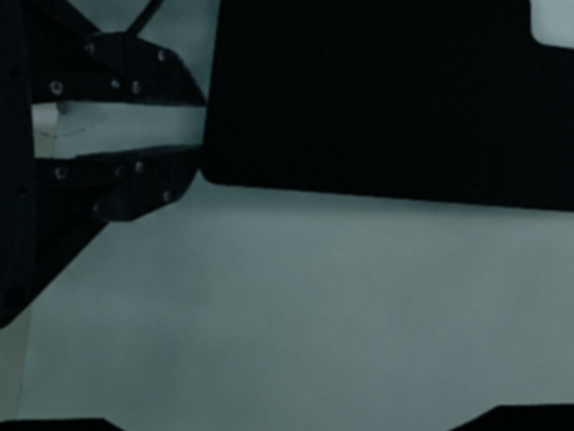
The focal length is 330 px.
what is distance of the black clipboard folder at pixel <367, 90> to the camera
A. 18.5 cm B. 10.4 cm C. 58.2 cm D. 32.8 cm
A
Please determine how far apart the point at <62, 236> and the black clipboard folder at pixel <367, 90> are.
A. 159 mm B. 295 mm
A
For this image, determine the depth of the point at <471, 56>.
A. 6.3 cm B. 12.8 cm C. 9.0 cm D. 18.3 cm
D
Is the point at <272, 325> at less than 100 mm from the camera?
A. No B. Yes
A
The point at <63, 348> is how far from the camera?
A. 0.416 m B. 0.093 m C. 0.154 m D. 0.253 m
D
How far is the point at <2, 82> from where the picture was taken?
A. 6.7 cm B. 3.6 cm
A
